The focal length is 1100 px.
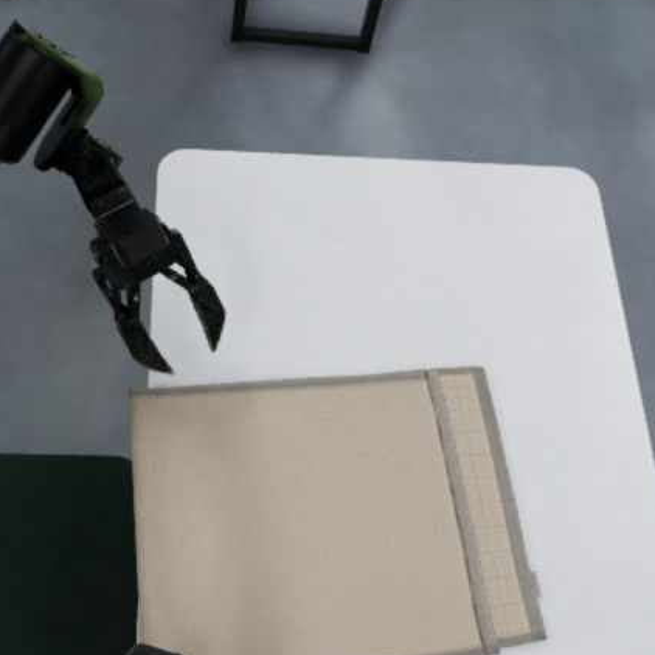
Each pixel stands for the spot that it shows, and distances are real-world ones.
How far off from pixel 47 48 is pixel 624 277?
5.527 feet

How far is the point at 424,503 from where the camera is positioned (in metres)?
1.248

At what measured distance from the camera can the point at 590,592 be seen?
48.38 inches

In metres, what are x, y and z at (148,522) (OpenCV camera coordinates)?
(-0.191, 0.207, 1.196)

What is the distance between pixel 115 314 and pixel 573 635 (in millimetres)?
604

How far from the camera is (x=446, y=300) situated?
138.6 centimetres

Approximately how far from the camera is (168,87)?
2.498 m

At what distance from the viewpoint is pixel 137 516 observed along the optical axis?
119.8cm

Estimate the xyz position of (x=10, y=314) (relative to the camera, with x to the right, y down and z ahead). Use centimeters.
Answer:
(-61.7, -2.6, 217.0)

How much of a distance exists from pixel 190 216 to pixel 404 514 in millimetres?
463

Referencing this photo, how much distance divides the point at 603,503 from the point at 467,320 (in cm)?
27.5

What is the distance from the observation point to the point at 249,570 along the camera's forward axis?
1.188 meters

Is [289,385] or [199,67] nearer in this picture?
[289,385]

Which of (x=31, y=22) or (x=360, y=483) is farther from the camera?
(x=31, y=22)

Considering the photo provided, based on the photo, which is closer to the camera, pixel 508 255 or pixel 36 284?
pixel 508 255

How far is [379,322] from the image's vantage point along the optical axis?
1.359 metres

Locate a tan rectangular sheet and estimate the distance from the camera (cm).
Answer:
(320, 477), 124.8 cm

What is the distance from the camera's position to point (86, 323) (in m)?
2.183
